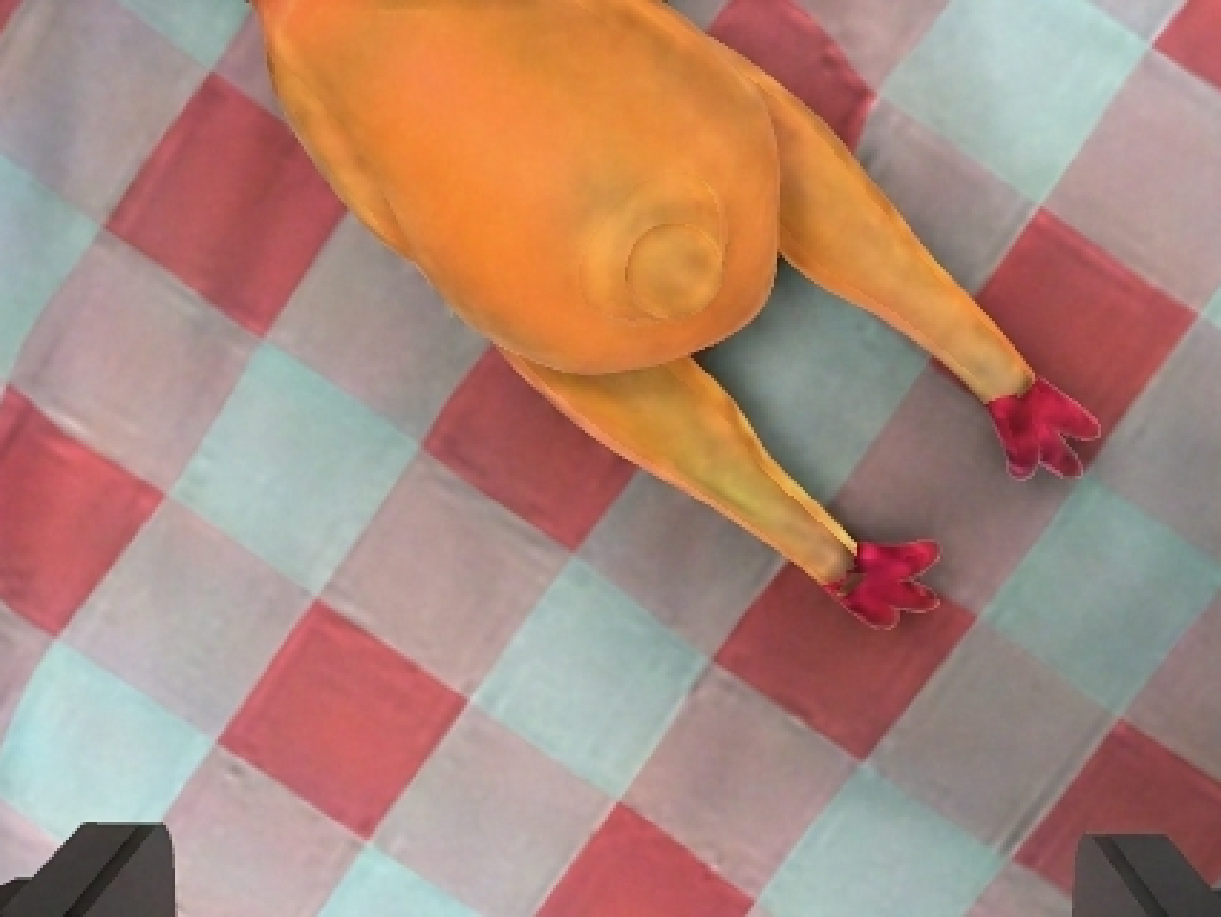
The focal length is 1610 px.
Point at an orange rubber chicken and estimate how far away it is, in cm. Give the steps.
Position in the image: (589, 267)
Opposite edges: (528, 381), (796, 99)
Size in pixels = sqrt((796 - 528)^2 + (381 - 99)^2) = 389 px
Physical size: about 7.4 cm
Distance = focal length * physical size / size in pixels = 1610 * 7.4 / 389 = 30.6 cm
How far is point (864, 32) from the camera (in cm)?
33.3
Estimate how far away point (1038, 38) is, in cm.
33.3
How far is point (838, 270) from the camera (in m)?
0.313
